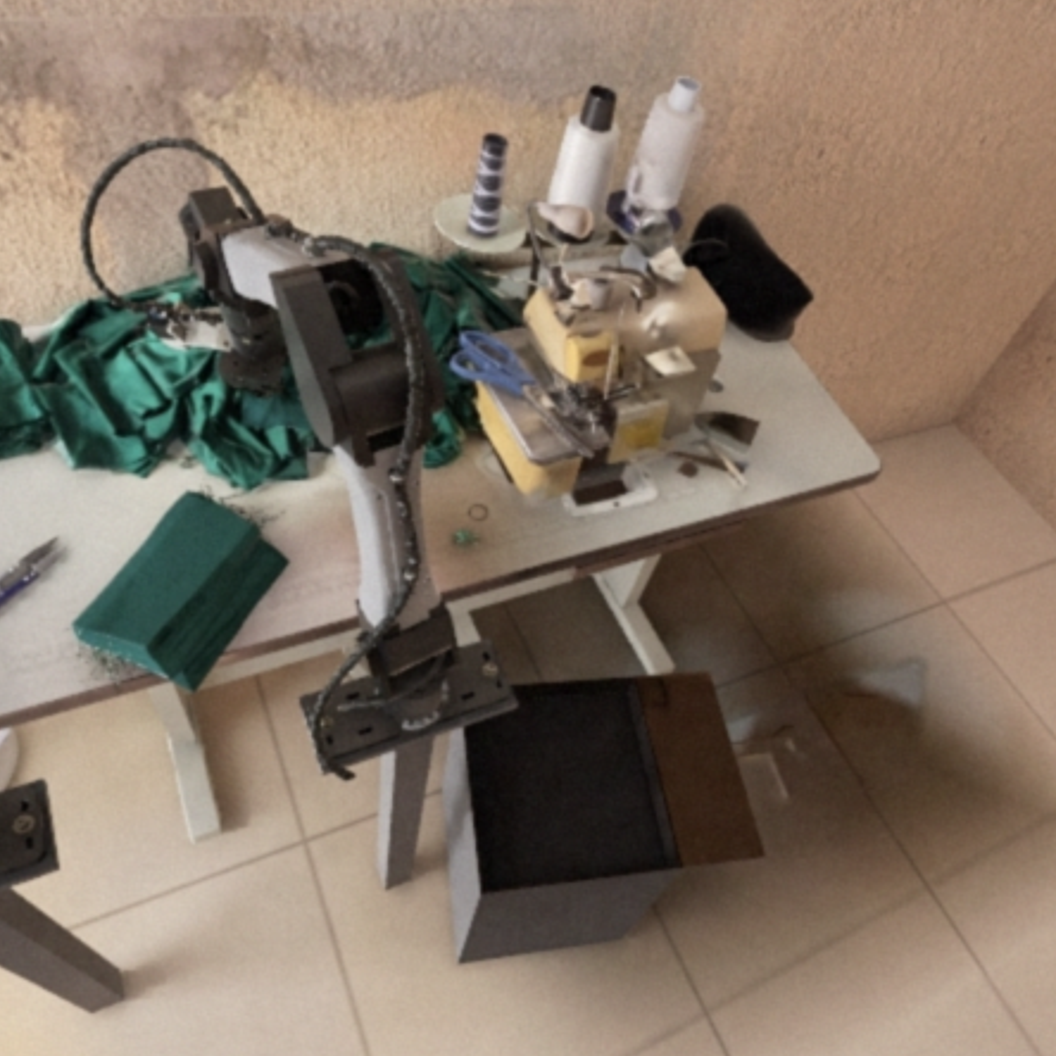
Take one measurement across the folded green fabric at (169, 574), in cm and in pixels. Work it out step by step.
Actual span ~ 18.9 cm
Endpoints: (109, 646), (229, 504)
Span in pixels = sqrt((229 - 109)**2 + (646 - 504)**2) = 186 px
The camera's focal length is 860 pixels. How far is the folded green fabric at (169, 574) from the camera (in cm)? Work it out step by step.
Distance from the camera = focal length * actual span / span in pixels = 860 * 18.9 / 186 = 87.4 cm
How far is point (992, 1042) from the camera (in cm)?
148.0
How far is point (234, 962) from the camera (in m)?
1.333
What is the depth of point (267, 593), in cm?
94.7
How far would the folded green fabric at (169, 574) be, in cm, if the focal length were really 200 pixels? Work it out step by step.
Distance from the camera = focal length * actual span / span in pixels = 200 * 18.9 / 186 = 20.3 cm
